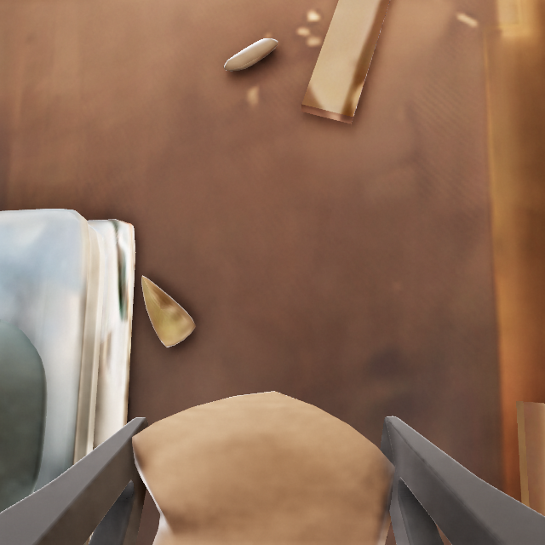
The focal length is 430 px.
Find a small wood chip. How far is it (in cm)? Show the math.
Location: (268, 45)
Edge pixels: (225, 70), (276, 40)
Apparent size = √((276 − 225)² + (70 − 40)²) = 59 px
Actual size ≈ 3.2 cm
Distance = focal length × actual size / apparent size = 430 × 3.2 / 59 = 23.3 cm
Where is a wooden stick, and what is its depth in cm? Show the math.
Location: (360, 25)
Edge pixels: (322, 48), (370, 63)
Apparent size = √((370 − 322)² + (63 − 48)²) = 50 px
Actual size ≈ 2.7 cm
Distance = focal length × actual size / apparent size = 430 × 2.7 / 50 = 23.2 cm
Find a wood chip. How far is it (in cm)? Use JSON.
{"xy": [168, 318], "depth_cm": 19.6}
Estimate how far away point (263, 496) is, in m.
0.096
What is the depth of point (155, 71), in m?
0.241
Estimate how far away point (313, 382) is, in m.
0.195
